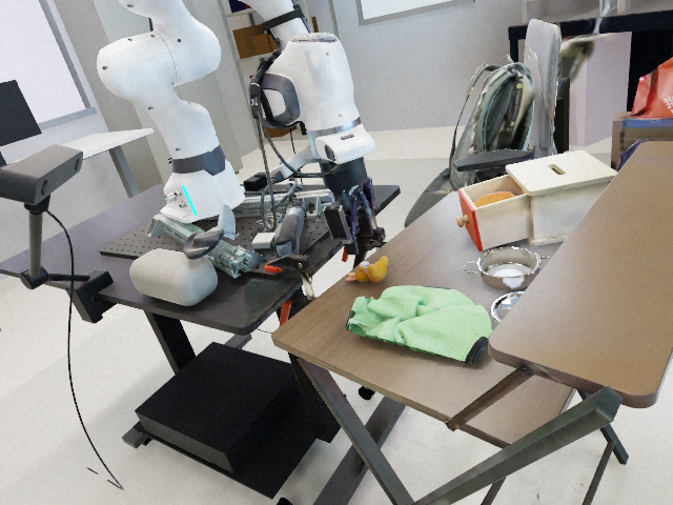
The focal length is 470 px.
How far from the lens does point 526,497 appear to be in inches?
46.44

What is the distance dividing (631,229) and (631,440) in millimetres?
939

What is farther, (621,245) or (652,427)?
(652,427)

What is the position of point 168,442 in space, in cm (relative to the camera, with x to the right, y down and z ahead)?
(-52.1, 59.0, 146.0)

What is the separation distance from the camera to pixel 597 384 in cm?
40.1

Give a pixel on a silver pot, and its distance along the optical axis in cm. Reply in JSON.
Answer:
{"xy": [511, 273], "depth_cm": 79.6}

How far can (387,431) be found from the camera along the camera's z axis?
1379 millimetres

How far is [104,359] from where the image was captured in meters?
2.14

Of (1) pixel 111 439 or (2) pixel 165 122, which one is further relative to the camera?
(1) pixel 111 439

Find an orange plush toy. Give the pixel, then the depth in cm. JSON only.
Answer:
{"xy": [380, 271], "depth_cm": 85.1}

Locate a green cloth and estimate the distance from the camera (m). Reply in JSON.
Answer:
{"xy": [469, 331], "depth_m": 0.642}

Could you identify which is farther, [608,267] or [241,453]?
[241,453]

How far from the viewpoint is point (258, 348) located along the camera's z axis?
1.97 metres

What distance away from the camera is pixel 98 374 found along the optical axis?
2.05 m

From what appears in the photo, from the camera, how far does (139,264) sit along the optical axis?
900mm

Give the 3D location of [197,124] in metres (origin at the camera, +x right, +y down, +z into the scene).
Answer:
(-0.296, -0.272, 1.000)

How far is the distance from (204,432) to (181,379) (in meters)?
0.29

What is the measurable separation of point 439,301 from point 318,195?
18.98 inches

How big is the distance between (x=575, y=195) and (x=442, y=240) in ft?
0.84

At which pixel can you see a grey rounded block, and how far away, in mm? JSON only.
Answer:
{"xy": [169, 280], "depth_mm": 833}

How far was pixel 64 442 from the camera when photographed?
1707mm
